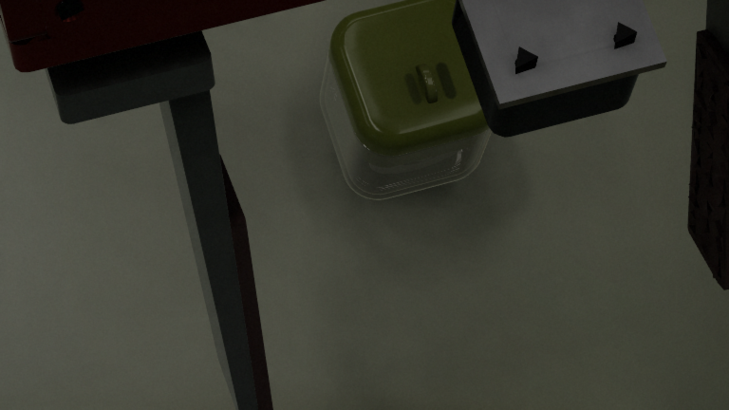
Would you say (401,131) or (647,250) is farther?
(647,250)

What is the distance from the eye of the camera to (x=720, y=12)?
41.6 cm

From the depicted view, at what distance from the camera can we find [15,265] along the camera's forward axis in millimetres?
623

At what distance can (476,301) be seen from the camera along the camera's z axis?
63.3 centimetres

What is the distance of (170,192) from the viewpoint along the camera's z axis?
2.085 feet

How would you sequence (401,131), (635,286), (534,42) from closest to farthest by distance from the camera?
(534,42), (401,131), (635,286)

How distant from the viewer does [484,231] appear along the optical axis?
641mm

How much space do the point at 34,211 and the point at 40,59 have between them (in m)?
0.289

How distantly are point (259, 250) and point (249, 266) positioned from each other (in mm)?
228

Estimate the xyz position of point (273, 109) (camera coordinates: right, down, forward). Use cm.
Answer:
(-2.7, -2.8, 64.8)

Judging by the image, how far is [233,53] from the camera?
653 millimetres

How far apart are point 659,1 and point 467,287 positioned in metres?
0.112

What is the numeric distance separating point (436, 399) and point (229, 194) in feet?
0.761

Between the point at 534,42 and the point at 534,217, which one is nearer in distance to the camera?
the point at 534,42

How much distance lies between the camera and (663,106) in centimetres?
66.1

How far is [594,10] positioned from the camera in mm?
340

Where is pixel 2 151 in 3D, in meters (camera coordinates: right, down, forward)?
(-0.104, -0.015, 0.635)
